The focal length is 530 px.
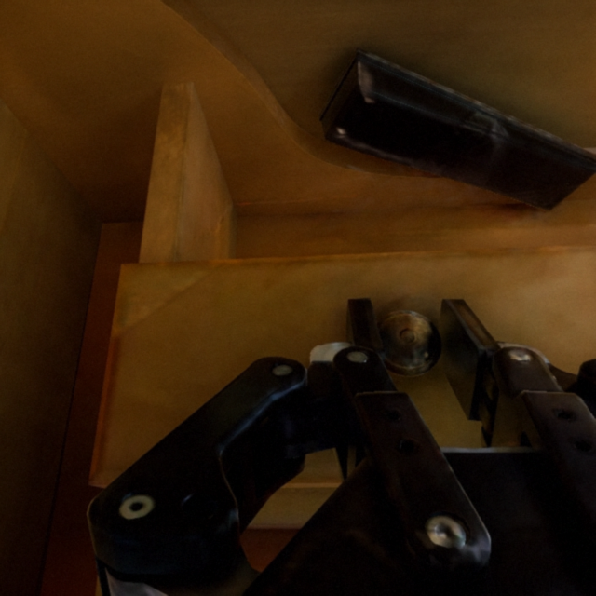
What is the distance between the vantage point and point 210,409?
0.351 feet

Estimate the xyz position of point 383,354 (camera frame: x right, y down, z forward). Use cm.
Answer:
(2.2, 1.4, 13.4)

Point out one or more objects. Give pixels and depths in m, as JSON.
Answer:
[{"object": "black elongated box", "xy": [402, 98], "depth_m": 0.298}]

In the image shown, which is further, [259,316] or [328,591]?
[259,316]

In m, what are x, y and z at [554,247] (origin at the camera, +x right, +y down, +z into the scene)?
(0.094, -0.019, 0.193)

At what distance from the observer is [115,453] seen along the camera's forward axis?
0.572 ft

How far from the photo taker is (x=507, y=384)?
4.55 inches

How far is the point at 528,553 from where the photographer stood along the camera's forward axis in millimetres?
76

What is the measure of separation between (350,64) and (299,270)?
16.0 cm

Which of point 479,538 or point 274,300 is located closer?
point 479,538

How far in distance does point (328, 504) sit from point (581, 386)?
0.231ft

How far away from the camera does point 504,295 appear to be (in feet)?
0.61

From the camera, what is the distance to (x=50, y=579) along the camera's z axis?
325 mm

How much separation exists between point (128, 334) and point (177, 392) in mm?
30

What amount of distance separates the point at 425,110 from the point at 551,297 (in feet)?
0.53

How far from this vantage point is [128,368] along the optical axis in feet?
0.61

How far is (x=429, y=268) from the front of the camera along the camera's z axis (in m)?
0.19

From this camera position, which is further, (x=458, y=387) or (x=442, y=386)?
(x=442, y=386)
